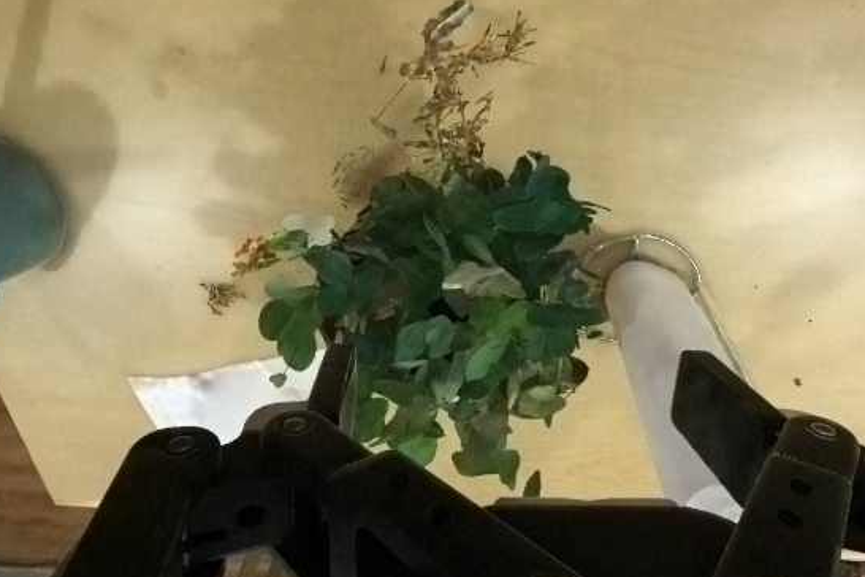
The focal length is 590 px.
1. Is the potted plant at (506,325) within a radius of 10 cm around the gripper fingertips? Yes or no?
No.
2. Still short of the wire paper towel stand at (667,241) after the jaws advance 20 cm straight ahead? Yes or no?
Yes.
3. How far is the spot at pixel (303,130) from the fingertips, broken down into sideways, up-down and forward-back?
Left 12.5 cm, up 3.4 cm and forward 42.1 cm.
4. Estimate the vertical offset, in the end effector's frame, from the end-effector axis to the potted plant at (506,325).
Down 7.1 cm.
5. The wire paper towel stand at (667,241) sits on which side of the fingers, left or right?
Right.
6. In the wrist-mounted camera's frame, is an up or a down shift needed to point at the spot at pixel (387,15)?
Up.
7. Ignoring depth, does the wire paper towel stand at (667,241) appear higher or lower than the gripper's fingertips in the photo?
Higher.
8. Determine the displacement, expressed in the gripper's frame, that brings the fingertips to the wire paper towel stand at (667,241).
Right 21.6 cm, down 6.6 cm and forward 37.8 cm.
